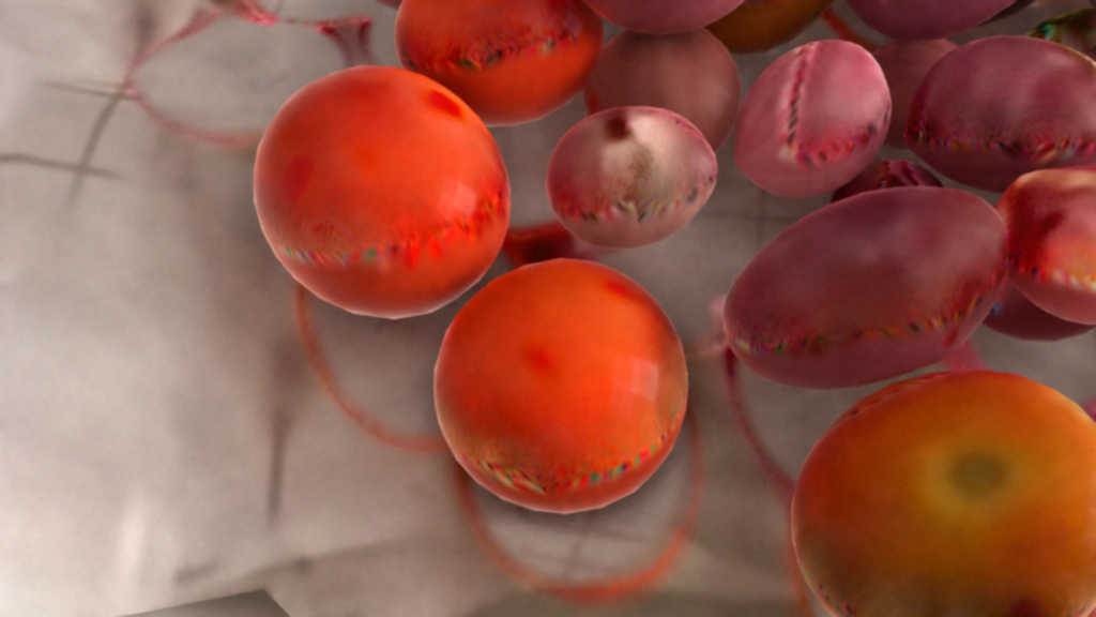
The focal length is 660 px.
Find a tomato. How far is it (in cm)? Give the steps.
Location: (368, 182)
Edges: (278, 111), (485, 272)
Apparent size = √((485 - 278)² + (272 - 111)²) = 262 px
True size ≈ 4.6 cm
Depth = focal length × true size / apparent size = 660 × 4.6 / 262 = 11.6 cm
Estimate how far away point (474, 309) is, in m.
0.109
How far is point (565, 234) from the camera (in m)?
0.151
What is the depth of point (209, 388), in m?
0.132
